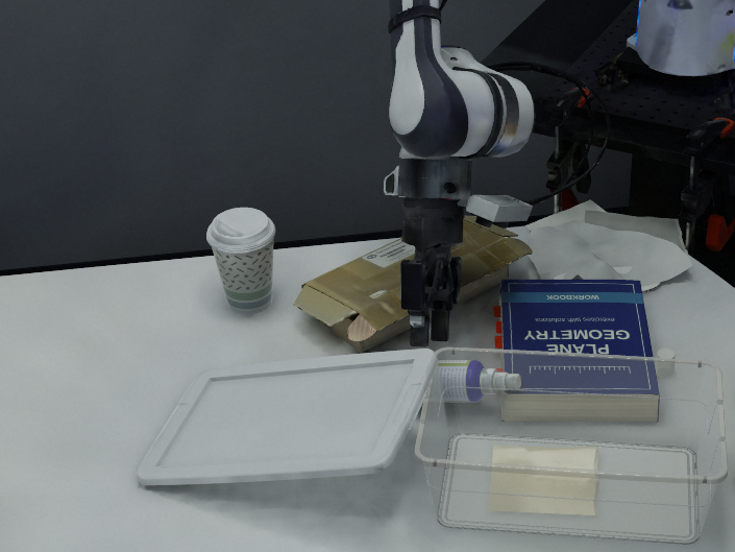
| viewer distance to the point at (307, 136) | 3.18 m |
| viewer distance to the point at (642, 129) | 2.12 m |
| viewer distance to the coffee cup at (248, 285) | 2.00 m |
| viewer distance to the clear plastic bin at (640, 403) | 1.76 m |
